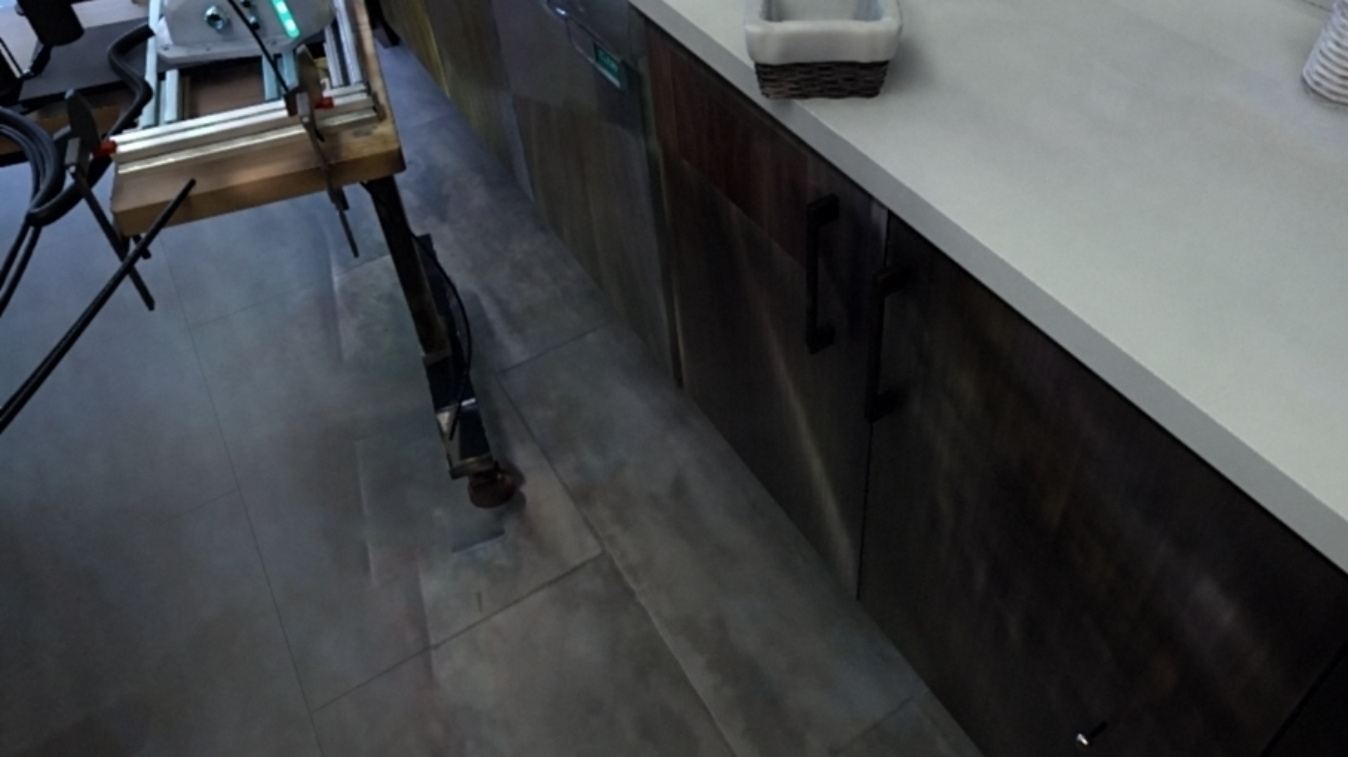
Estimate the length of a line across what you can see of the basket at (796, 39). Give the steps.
Physical size ≈ 15.0 cm
Opposite edges: (744, 20), (902, 20)
Size in pixels = 902 - 744 = 158 px
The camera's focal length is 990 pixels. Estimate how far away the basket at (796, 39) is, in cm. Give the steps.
Depth = focal length × physical size / size in pixels = 990 × 15.0 / 158 = 94.0 cm
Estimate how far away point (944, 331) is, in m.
0.945
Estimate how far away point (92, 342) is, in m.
1.980
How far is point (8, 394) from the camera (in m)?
1.881
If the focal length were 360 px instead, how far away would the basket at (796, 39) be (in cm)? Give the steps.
Depth = focal length × physical size / size in pixels = 360 × 15.0 / 158 = 34.2 cm
